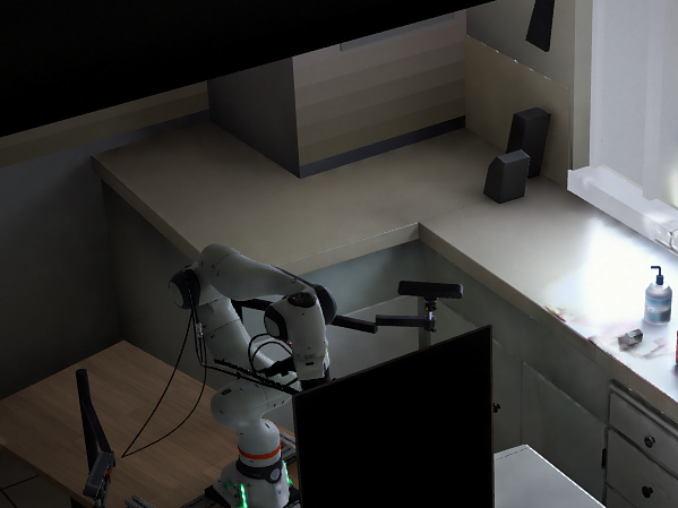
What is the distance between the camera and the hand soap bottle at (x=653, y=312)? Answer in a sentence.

From the viewpoint of this photo, the hand soap bottle at (x=653, y=312) is 5.21 meters away.

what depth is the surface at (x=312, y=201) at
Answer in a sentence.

The surface at (x=312, y=201) is at a depth of 6.08 meters.

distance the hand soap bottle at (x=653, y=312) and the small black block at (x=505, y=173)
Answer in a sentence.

A straight line from the hand soap bottle at (x=653, y=312) to the small black block at (x=505, y=173) would be 0.91 meters long.

